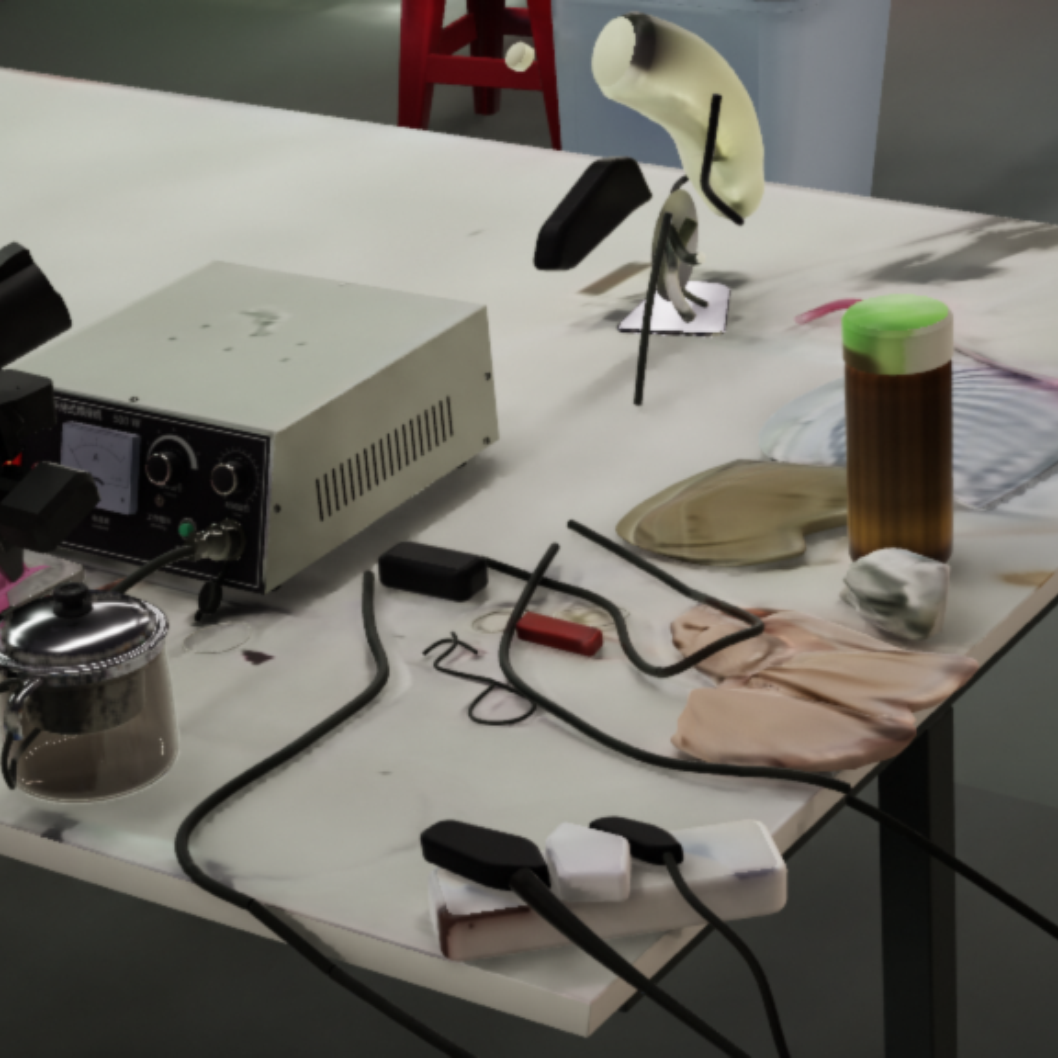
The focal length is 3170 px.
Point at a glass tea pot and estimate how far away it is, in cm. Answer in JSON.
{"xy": [111, 737], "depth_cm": 193.4}
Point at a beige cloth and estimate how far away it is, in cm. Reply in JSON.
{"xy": [840, 687], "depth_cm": 199.8}
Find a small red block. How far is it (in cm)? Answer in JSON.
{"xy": [566, 638], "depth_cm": 210.4}
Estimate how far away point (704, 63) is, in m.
2.500
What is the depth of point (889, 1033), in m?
2.246
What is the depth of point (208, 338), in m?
2.323
